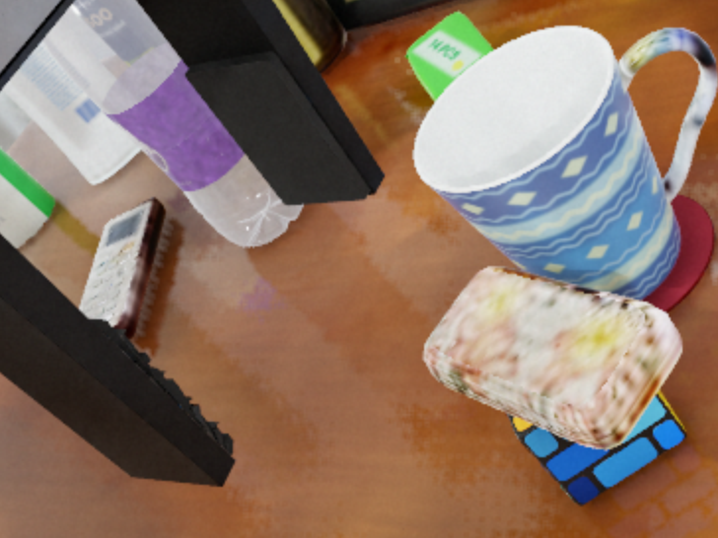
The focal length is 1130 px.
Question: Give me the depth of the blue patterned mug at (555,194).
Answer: around 0.446m

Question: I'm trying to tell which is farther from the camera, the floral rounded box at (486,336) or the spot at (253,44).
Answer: the floral rounded box at (486,336)

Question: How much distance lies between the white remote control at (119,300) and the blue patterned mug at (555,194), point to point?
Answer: around 0.405m

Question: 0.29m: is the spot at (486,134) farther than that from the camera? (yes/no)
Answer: yes

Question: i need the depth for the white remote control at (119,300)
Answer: around 0.771m

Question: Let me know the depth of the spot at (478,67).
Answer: around 0.510m

